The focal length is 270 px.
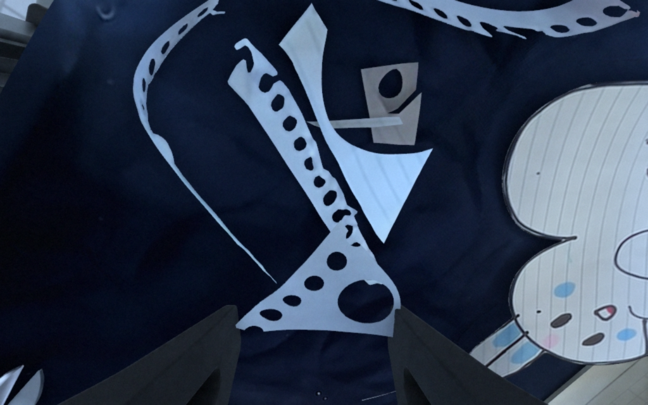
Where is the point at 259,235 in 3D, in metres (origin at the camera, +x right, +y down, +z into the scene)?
(-0.031, 0.016, 0.130)

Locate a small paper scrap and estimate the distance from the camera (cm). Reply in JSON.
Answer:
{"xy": [381, 110], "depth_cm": 11.2}

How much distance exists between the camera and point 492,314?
0.534ft

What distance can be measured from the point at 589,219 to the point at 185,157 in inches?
7.70

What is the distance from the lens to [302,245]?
132 millimetres

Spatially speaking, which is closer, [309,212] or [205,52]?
[205,52]

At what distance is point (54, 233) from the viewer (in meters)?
0.118

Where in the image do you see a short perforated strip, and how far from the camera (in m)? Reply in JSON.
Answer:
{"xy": [296, 159], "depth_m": 0.114}

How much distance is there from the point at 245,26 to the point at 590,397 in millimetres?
320

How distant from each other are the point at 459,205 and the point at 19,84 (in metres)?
0.197

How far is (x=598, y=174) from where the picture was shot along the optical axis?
0.130m

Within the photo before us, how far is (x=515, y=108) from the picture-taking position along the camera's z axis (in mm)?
124

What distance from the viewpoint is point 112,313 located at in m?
0.131

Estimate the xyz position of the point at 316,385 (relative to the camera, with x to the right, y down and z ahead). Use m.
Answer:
(-0.004, 0.111, 0.163)

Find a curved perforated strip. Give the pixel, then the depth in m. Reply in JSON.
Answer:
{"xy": [543, 22], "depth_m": 0.101}

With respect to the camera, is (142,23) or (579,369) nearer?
(142,23)

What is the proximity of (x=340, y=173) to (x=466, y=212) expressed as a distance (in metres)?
0.069

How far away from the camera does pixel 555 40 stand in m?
0.115

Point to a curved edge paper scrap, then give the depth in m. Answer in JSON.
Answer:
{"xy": [372, 176], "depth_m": 0.123}

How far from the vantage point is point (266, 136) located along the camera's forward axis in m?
0.111

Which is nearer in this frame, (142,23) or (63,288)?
(142,23)
